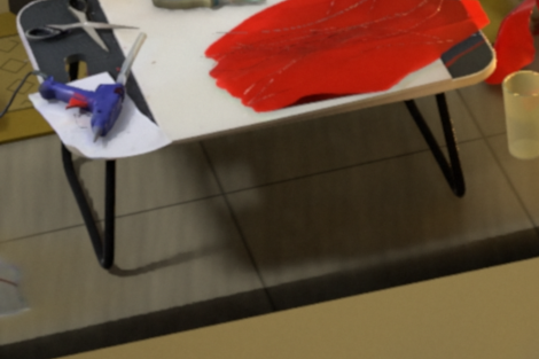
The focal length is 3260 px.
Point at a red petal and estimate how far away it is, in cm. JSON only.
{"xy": [396, 64], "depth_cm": 449.1}
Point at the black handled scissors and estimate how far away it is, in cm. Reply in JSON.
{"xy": [55, 33], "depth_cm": 458.1}
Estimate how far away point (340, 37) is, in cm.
455.6
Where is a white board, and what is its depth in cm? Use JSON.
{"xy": [166, 73], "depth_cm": 449.8}
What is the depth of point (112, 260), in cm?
453.1
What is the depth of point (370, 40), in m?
4.55
